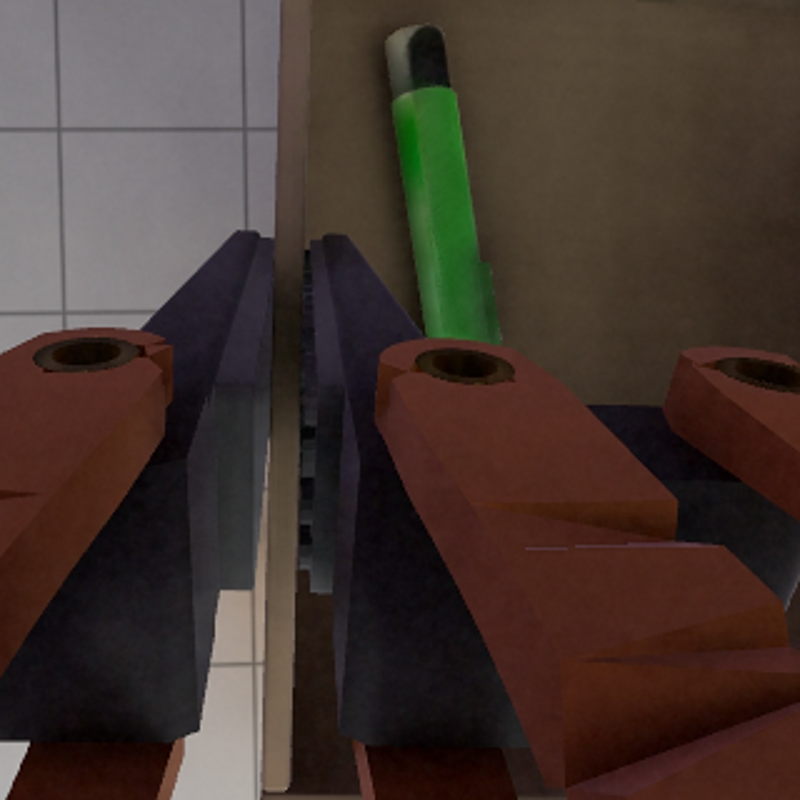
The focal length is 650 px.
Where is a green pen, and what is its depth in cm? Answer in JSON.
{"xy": [421, 116], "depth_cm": 20.1}
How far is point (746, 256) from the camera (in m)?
0.225
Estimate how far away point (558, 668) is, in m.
0.018
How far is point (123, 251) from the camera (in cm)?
121.2
